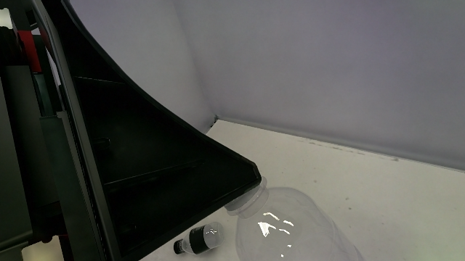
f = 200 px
Q1. Give me a length estimate for the clear plastic bottle @ (203, 242). I need it in centimeters.
A1. 12.7

Q2. How far off is the clear plastic bottle @ (203, 242) from whoever took this picture, in centimeters?
A2. 49.5

